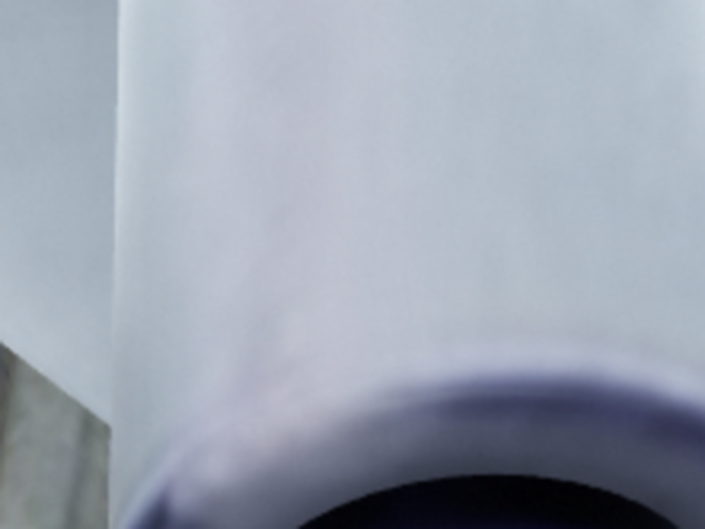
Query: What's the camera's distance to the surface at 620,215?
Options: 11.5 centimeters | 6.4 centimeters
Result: 11.5 centimeters
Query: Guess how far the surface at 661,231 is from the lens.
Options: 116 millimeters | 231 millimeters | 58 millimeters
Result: 116 millimeters
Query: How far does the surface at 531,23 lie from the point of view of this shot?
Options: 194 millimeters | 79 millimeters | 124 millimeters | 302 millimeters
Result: 124 millimeters
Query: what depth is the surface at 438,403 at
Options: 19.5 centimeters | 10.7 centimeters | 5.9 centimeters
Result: 10.7 centimeters
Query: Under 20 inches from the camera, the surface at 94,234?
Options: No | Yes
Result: Yes
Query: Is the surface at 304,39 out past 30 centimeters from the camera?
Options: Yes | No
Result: No
